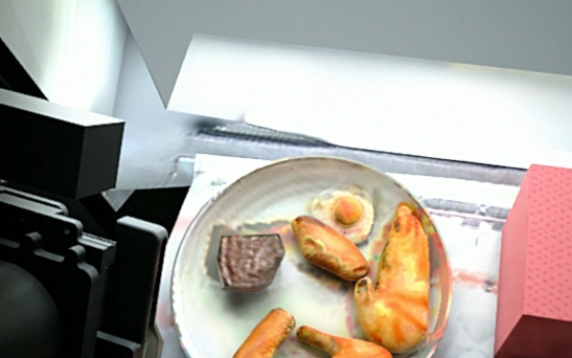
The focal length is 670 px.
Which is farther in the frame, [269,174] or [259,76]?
[259,76]

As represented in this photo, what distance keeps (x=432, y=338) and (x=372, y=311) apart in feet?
0.14

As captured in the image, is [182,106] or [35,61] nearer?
[35,61]

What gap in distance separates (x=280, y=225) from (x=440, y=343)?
0.14 metres

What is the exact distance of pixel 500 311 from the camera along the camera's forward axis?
442 mm

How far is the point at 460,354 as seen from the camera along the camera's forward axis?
0.45m

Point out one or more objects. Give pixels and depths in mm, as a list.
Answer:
- yellow orange food (396, 306): 443 mm

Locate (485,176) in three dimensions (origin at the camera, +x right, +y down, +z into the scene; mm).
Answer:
(162, -2, 535)

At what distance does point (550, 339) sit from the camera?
1.271 feet

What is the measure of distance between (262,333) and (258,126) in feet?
0.66

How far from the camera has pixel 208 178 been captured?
0.54 meters

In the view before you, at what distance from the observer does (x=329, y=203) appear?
19.75 inches

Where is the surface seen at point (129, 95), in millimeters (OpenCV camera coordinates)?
(-140, -74, 612)

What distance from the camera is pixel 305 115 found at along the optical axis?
585 mm

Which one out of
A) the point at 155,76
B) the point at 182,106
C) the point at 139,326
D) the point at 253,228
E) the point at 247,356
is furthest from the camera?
the point at 155,76

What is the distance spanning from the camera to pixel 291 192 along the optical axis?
513 mm

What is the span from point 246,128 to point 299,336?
20.2cm

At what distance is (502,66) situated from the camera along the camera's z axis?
586 millimetres
